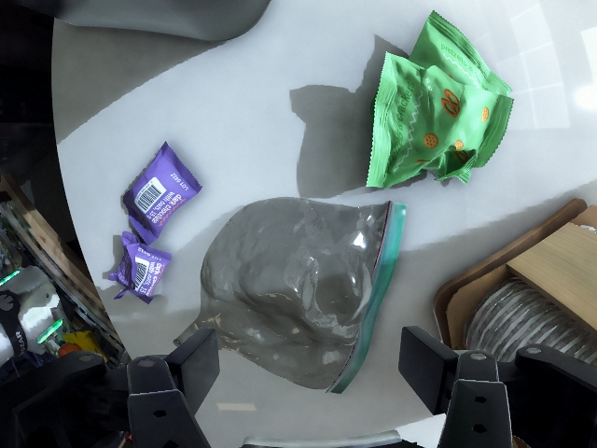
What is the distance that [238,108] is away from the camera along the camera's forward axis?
185 millimetres

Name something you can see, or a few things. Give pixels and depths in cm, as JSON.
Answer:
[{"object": "green snack packet", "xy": [464, 127], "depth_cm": 13.9}, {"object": "wooden container", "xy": [559, 262], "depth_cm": 13.9}, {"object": "clear plastic bag", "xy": [258, 272], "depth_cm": 16.9}]

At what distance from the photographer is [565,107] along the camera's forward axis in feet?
0.527

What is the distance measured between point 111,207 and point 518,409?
0.296m

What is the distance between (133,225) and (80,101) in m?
0.140

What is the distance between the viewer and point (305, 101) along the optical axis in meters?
0.182

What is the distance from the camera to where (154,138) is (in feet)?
0.634

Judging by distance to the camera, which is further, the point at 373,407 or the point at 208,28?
the point at 373,407

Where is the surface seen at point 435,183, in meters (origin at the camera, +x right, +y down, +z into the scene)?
(0.106, -0.032, 0.192)

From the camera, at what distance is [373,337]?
22.9 centimetres

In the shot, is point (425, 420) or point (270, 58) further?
point (425, 420)

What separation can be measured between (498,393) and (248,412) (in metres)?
0.318

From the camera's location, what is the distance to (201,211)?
20.7 centimetres

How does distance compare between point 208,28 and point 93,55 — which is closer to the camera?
point 208,28

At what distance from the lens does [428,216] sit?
0.651 feet

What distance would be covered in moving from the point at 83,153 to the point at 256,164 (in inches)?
7.02

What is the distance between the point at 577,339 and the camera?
92mm

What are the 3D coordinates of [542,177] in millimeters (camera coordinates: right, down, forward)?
(232, -44, 182)
